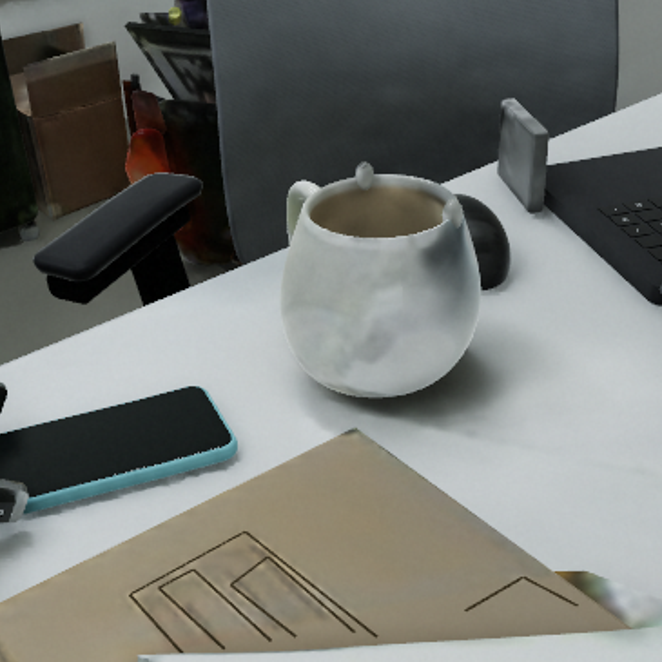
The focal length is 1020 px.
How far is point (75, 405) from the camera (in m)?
0.619
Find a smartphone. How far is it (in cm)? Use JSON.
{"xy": [53, 474], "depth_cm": 54.8}
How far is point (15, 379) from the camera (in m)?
0.650
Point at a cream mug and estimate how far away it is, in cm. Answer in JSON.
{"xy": [352, 276], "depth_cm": 54.2}
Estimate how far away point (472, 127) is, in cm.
121.9
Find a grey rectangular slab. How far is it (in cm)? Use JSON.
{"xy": [521, 151], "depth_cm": 76.1}
